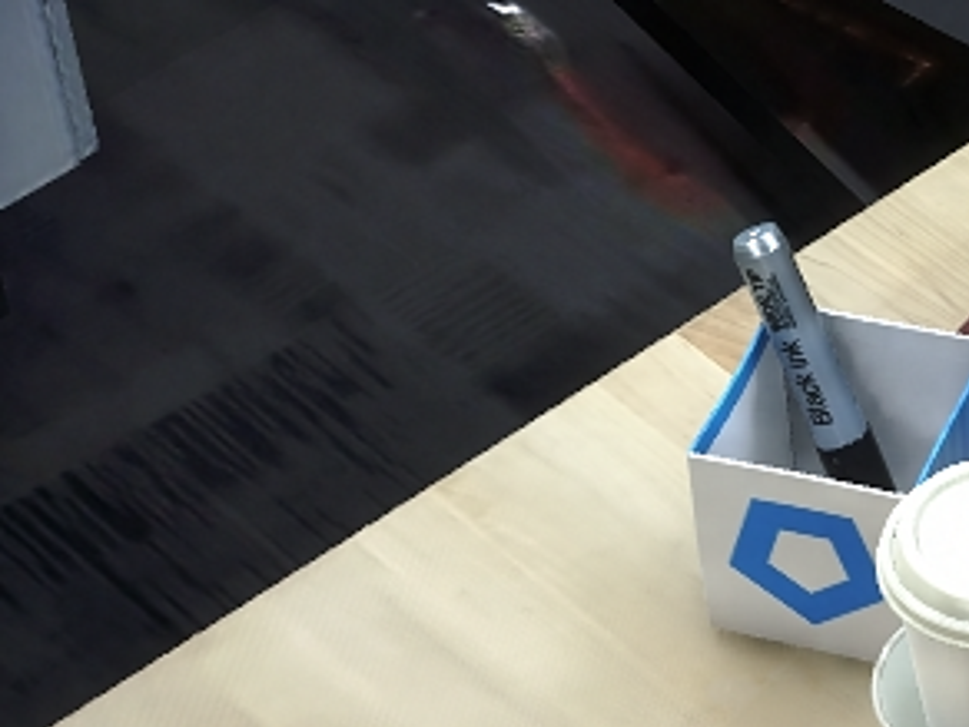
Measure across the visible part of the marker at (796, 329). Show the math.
Physical span ≈ 9.2 cm
Endpoints: (752, 229), (846, 444)
Apparent span = √((846 − 752)² + (444 − 229)²) = 235 px
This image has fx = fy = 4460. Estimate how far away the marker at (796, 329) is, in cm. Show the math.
Depth = focal length × physical span / apparent span = 4460 × 9.2 / 235 = 174.6 cm
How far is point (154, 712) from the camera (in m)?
1.711
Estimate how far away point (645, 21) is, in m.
3.213
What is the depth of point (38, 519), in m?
3.056
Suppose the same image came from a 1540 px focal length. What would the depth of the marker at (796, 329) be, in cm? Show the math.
Depth = focal length × physical span / apparent span = 1540 × 9.2 / 235 = 60.3 cm
